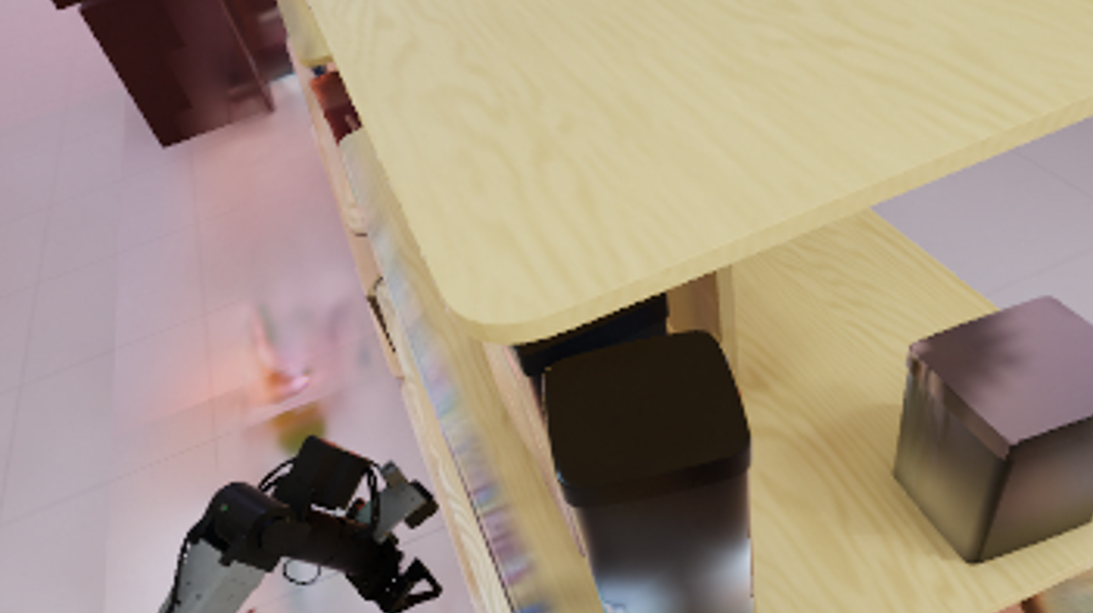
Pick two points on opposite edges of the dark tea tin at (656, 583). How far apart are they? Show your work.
Actual size ≈ 11.1 cm
Edge pixels: (598, 596), (753, 564)
Size in the image = √((753 − 598)² + (596 − 564)²) = 158 px
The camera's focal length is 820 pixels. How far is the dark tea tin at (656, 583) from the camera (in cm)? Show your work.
Depth = focal length × actual size ÷ size in the image = 820 × 11.1 ÷ 158 = 57.6 cm
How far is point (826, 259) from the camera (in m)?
0.970
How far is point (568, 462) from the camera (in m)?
0.494
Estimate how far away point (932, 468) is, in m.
0.674
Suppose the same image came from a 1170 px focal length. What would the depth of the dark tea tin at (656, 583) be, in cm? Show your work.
Depth = focal length × actual size ÷ size in the image = 1170 × 11.1 ÷ 158 = 82.2 cm
